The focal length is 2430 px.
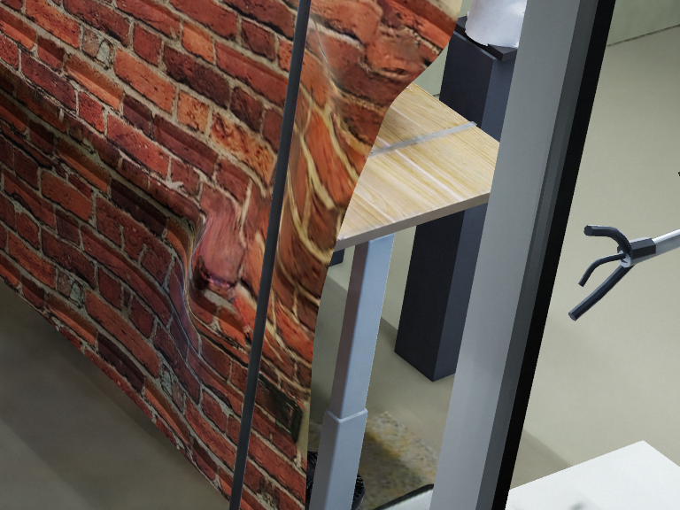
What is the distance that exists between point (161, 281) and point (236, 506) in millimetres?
491

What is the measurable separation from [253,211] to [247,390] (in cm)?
32.4

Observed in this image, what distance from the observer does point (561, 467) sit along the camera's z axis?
5.505 m

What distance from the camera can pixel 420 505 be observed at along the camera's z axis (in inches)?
207.33

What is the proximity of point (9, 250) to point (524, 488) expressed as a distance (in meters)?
1.192

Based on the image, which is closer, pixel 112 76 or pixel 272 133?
pixel 272 133

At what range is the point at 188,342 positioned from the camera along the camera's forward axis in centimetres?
457.7

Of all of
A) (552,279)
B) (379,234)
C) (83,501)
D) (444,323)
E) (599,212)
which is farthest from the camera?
(599,212)

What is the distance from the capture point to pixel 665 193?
6603 millimetres

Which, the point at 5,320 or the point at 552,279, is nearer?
the point at 552,279

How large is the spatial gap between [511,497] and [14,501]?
1.072 meters

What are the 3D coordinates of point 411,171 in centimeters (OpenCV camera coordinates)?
(14.1, -16.5, 480.0)

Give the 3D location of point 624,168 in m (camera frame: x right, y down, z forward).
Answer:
(0.784, -0.238, 6.687)

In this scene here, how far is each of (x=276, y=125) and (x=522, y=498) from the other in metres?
1.035

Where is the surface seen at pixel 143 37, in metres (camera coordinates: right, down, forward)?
(-0.366, -0.406, 4.532)

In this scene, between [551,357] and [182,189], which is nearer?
[182,189]

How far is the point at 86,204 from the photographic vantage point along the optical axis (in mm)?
4818

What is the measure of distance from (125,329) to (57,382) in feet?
2.407

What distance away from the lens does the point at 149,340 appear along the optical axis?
4.763 m

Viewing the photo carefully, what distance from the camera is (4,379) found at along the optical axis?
18.064 ft

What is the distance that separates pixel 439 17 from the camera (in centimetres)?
373.0

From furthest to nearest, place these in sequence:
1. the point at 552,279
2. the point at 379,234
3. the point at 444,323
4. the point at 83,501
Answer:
1. the point at 444,323
2. the point at 83,501
3. the point at 379,234
4. the point at 552,279

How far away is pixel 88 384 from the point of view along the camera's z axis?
5531 mm
